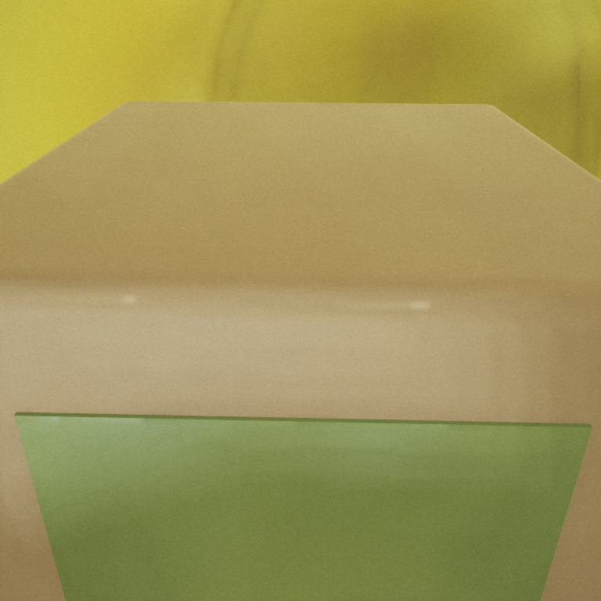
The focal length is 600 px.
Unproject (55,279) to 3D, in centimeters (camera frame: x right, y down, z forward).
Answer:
(-1.6, -0.1, 3.8)

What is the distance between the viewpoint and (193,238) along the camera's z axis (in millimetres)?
44

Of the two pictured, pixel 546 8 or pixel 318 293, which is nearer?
pixel 318 293

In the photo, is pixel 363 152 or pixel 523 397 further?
pixel 363 152

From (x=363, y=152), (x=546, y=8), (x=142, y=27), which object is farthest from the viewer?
(x=546, y=8)

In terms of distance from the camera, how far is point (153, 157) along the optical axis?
0.210 ft

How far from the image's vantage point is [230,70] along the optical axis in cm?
27.8

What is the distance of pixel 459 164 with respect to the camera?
62 mm

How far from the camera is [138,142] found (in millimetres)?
70

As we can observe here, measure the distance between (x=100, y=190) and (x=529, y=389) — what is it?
1.56 inches

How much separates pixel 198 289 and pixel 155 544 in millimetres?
23

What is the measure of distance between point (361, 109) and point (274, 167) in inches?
1.31

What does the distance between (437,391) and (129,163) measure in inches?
1.58

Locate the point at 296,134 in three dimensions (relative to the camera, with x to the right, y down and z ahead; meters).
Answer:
(-0.001, -0.020, 0.074)

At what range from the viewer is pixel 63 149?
67mm

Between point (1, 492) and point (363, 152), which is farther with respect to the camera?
point (363, 152)

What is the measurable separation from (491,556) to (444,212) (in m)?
0.028

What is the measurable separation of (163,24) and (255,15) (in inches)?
2.88

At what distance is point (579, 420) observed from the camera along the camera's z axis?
1.62 inches

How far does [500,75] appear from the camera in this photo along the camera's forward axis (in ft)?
0.880

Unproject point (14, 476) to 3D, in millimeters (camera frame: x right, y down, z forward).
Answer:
(-22, 13, 45)

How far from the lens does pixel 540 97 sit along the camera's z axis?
0.270m

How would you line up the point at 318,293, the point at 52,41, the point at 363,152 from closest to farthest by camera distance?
the point at 318,293, the point at 363,152, the point at 52,41
